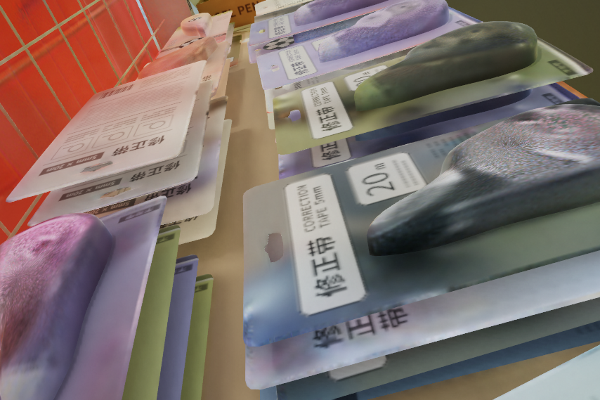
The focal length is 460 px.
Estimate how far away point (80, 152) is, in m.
0.240
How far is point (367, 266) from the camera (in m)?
0.144
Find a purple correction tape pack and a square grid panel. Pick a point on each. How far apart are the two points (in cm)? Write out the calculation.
Purple correction tape pack: at (400, 30), depth ≈ 31.2 cm
Square grid panel: at (15, 126), depth ≈ 27.6 cm
Offset across the image ≈ 24.7 cm
Depth offset = 31.2 − 27.6 = 3.6 cm
Distance = √(offset across the image² + depth offset²) = √(24.7² + 3.6²) = 25.0 cm
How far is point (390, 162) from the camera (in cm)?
18.8
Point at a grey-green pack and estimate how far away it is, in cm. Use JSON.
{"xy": [557, 188], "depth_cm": 13.6}
